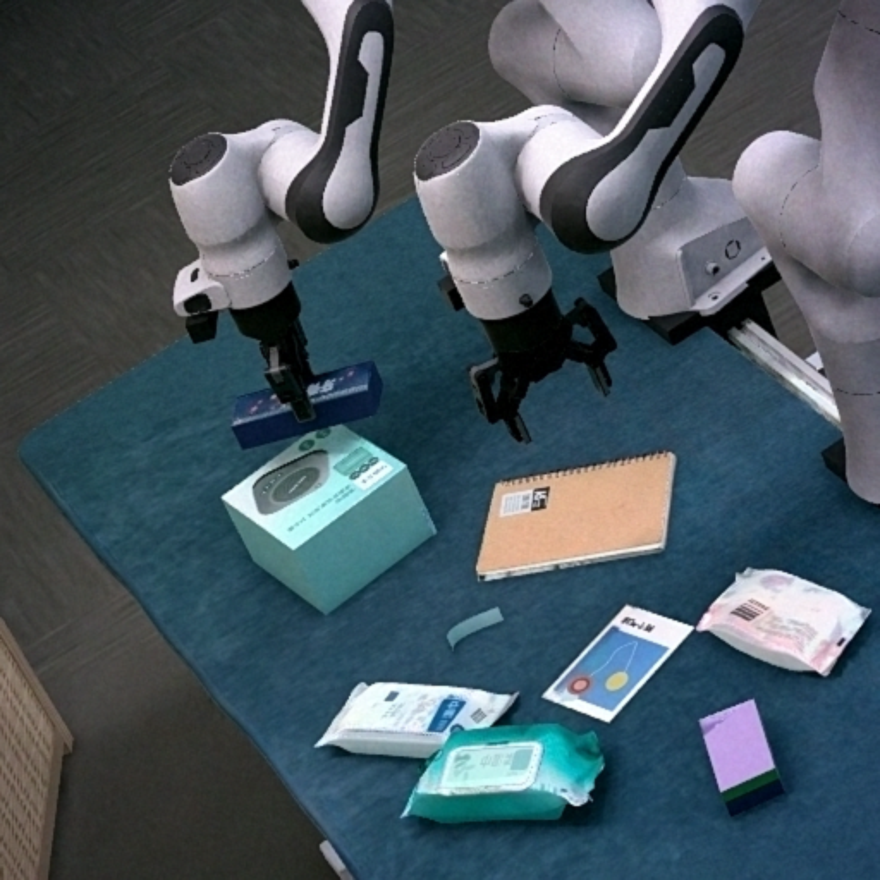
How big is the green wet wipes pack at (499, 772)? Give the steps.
True size ~ 18.4 cm
Endpoints: (419, 776), (603, 769)
Apparent size = sqrt((603 - 419)**2 + (776 - 769)**2) = 184 px
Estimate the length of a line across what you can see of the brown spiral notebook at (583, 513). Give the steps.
True size ~ 21.6 cm
Endpoints: (484, 530), (671, 499)
Apparent size = sqrt((671 - 484)**2 + (530 - 499)**2) = 190 px
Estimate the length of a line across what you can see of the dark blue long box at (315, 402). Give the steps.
True size ~ 17.4 cm
Endpoints: (232, 425), (383, 385)
Apparent size = sqrt((383 - 232)**2 + (425 - 385)**2) = 156 px
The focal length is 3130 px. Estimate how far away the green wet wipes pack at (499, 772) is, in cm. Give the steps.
Distance = focal length * true size / apparent size = 3130 * 18.4 / 184 = 313.0 cm
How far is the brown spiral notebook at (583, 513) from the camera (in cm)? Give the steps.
Distance = focal length * true size / apparent size = 3130 * 21.6 / 190 = 355.8 cm
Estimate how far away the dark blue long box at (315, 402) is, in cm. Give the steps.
Distance = focal length * true size / apparent size = 3130 * 17.4 / 156 = 349.1 cm
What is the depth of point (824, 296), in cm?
314.5
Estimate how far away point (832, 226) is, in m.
3.01
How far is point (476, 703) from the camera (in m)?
3.23
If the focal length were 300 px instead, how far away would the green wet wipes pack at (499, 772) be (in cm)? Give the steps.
Distance = focal length * true size / apparent size = 300 * 18.4 / 184 = 30.0 cm
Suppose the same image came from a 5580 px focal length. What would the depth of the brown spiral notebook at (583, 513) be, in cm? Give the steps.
Distance = focal length * true size / apparent size = 5580 * 21.6 / 190 = 634.4 cm
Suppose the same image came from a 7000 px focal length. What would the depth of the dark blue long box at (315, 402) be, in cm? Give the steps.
Distance = focal length * true size / apparent size = 7000 * 17.4 / 156 = 780.8 cm
